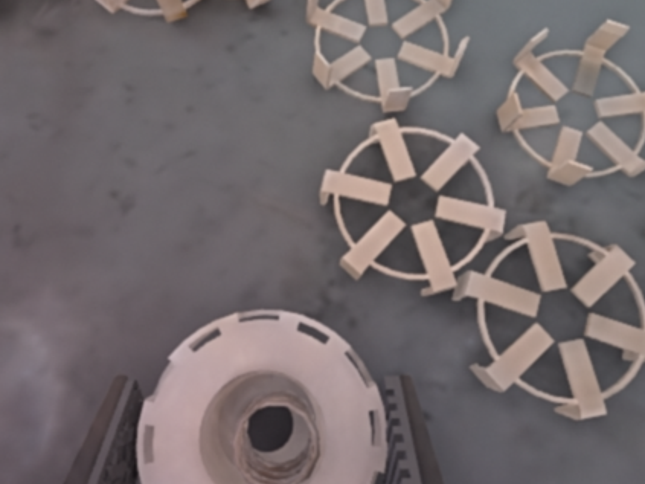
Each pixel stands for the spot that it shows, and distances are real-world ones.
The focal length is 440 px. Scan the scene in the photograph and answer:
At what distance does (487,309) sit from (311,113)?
98mm

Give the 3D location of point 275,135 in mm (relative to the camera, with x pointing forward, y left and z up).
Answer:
(171, 19, 42)

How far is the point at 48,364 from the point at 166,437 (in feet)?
0.224

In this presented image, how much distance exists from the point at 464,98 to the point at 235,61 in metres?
0.093

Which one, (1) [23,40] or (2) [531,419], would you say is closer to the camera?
(2) [531,419]

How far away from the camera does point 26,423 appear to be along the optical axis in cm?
14.2

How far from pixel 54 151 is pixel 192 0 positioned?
0.083 meters

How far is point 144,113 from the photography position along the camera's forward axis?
0.170 metres

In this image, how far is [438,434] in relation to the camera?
148 millimetres

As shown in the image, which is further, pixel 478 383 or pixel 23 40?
pixel 23 40

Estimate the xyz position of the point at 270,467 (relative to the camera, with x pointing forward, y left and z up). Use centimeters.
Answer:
(11.7, 1.4, -6.0)

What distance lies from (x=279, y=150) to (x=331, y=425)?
4.01 inches

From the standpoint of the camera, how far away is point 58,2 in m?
0.181

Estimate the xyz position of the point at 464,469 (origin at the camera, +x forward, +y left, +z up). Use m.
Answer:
(0.146, -0.046, -0.075)

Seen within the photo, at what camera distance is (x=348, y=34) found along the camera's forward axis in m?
0.181

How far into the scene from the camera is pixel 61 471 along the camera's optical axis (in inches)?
5.50

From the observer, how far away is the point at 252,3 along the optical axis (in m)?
0.177

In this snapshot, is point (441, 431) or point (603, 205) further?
point (603, 205)

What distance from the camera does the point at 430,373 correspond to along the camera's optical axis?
15.3 centimetres

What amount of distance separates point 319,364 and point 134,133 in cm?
11.7

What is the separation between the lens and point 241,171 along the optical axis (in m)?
0.167
